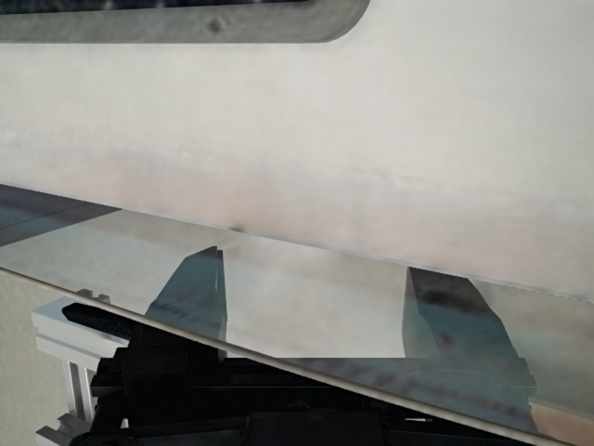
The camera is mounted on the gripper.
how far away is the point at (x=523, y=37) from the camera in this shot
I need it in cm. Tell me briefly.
Seen from the camera, the point at (x=523, y=37) lies at a depth of 11.3 centimetres.
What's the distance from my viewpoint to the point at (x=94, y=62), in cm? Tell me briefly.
From the lens, the point at (x=94, y=62) is about 17.4 centimetres away.
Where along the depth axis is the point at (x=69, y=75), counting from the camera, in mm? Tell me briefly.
The point at (x=69, y=75) appears at a camera distance of 181 millimetres.
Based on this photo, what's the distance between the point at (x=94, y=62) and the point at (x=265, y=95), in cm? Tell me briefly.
The Euclidean distance from the point at (x=94, y=62) to the point at (x=265, y=95) measures 5.7 centimetres.
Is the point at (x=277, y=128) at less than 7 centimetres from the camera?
no
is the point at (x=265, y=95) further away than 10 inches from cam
no
